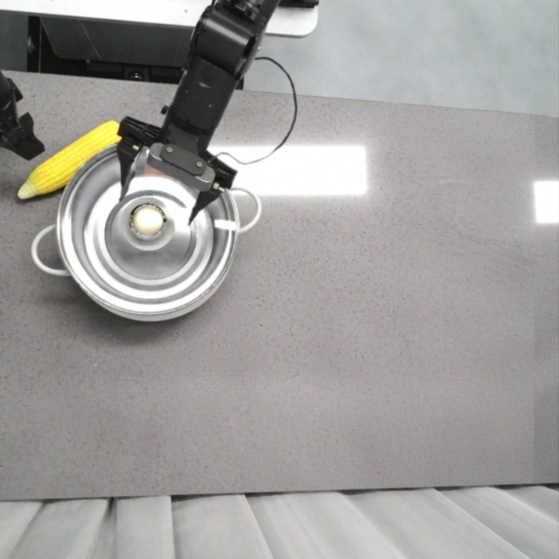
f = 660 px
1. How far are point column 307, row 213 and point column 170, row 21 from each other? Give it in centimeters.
41.6 cm.
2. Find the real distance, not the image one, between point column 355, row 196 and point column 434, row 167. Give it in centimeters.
14.6 cm.
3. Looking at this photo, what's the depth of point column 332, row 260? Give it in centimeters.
105.0 cm.
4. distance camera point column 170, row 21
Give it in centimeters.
112.4 cm.
